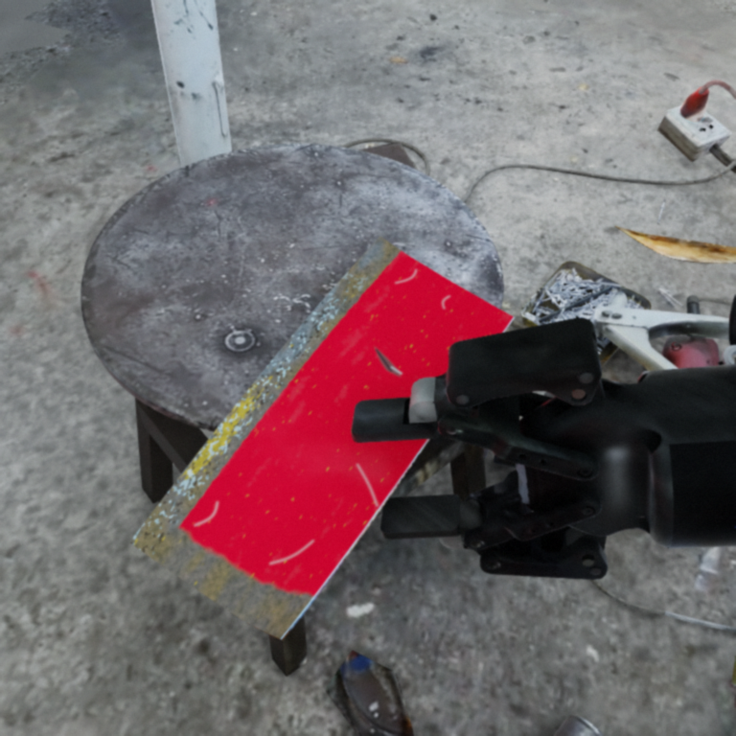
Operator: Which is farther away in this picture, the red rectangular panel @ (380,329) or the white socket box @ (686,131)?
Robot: white socket box
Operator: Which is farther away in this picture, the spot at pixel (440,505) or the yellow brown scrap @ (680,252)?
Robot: yellow brown scrap @ (680,252)
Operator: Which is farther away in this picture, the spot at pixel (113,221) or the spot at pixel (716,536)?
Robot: spot at pixel (113,221)
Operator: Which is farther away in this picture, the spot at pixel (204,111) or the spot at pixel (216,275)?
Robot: spot at pixel (204,111)
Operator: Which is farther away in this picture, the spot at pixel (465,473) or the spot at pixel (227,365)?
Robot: spot at pixel (465,473)
